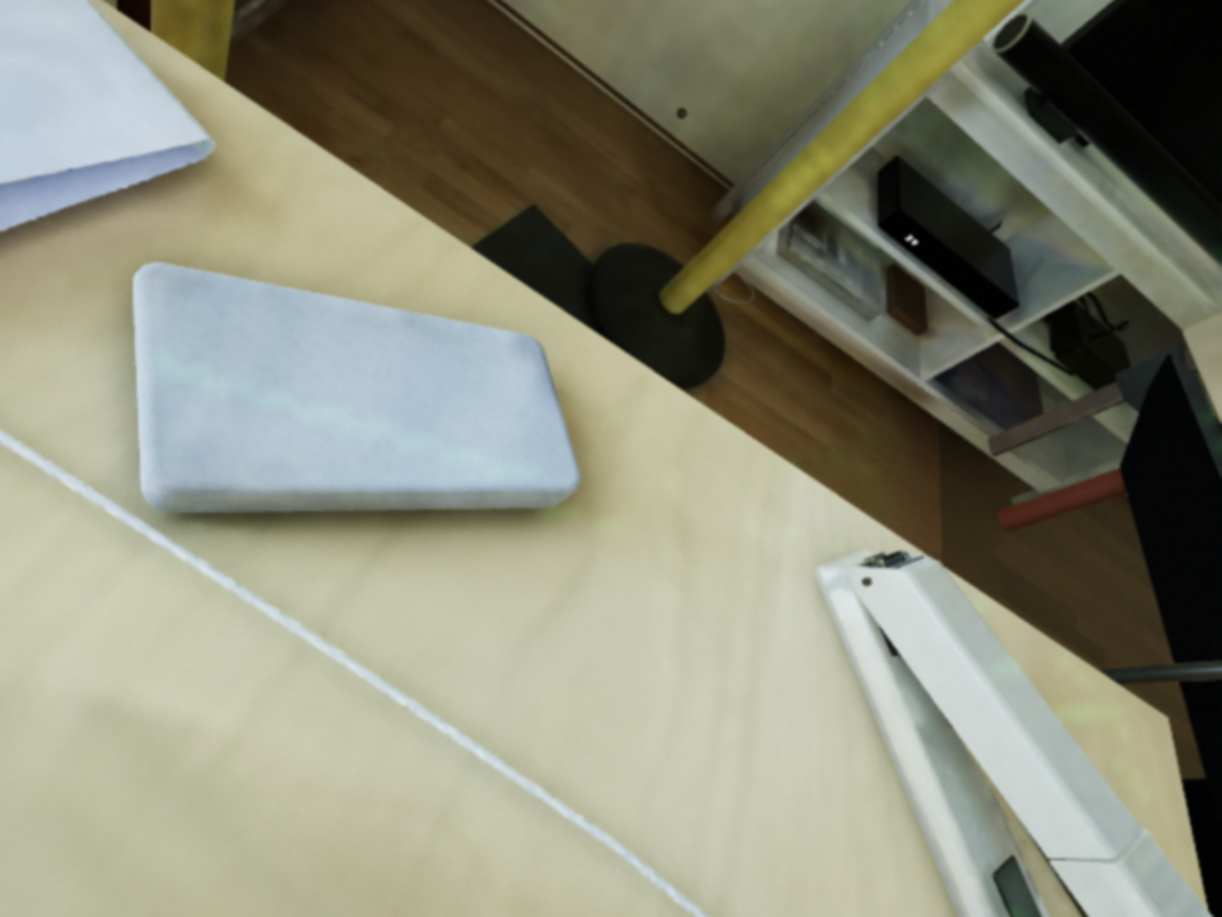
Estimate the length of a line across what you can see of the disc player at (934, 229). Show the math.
Physical span: about 39.0 cm
Endpoints: (878, 183), (1019, 299)
Span in pixels = sqrt((1019 - 878)^2 + (299 - 183)^2) = 183 px
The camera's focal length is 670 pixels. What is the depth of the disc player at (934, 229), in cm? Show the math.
Distance = focal length * physical span / span in pixels = 670 * 39.0 / 183 = 142.8 cm
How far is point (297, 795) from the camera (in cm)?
14.3
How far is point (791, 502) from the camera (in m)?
0.254
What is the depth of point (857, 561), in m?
0.244
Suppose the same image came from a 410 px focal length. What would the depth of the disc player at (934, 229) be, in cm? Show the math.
Distance = focal length * physical span / span in pixels = 410 * 39.0 / 183 = 87.4 cm
